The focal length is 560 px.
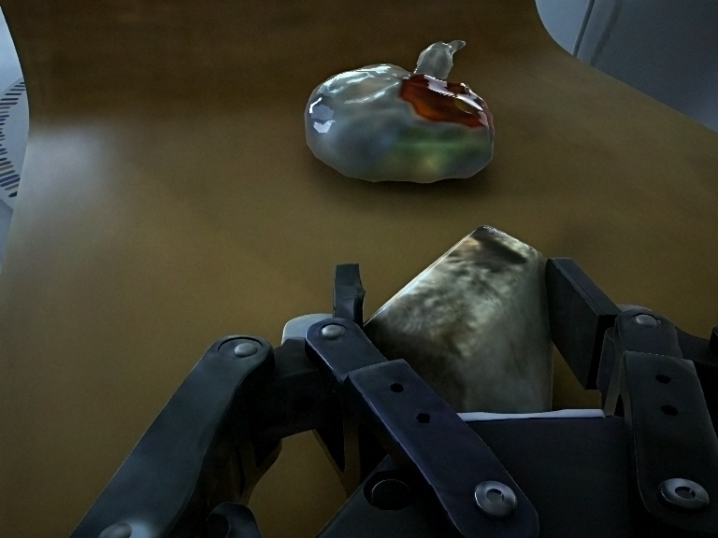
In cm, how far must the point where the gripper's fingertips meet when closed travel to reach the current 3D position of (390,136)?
10.5

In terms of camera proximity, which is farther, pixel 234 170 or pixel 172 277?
pixel 234 170

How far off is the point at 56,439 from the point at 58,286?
2.77 inches

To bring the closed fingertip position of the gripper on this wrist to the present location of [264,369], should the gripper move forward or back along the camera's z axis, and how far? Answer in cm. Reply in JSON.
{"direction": "back", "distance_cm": 6.0}

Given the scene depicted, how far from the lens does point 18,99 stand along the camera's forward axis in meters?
1.63

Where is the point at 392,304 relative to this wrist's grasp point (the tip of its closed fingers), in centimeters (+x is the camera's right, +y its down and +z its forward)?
(-1.8, 0.4, -2.4)

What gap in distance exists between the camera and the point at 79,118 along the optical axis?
0.32m

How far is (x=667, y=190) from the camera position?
0.849 ft

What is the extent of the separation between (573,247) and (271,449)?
159 millimetres

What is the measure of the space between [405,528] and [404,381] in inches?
1.00

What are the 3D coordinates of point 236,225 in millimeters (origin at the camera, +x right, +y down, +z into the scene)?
(-53, -19, 244)

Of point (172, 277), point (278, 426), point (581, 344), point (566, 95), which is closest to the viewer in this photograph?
point (278, 426)

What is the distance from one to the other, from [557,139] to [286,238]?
0.16m

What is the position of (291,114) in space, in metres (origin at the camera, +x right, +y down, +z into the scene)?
(-0.040, -0.092, 0.334)

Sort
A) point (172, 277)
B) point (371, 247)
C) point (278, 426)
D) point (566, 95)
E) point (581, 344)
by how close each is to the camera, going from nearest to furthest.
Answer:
1. point (278, 426)
2. point (581, 344)
3. point (172, 277)
4. point (371, 247)
5. point (566, 95)

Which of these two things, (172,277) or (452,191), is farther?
(452,191)

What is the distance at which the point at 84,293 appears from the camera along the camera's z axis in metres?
0.21

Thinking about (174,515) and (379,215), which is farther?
(379,215)

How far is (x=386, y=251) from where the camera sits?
0.23 m

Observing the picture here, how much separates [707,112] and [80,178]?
70.8 centimetres

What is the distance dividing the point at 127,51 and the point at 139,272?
192 millimetres

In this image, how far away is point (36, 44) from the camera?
33.0 cm

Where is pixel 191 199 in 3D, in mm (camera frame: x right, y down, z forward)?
(-77, -32, 258)

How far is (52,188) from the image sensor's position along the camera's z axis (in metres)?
0.26

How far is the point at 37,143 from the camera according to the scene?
11.83 inches

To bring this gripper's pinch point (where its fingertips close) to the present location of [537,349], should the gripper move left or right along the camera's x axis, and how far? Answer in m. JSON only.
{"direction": "right", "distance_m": 0.023}

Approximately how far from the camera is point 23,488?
14.8 centimetres
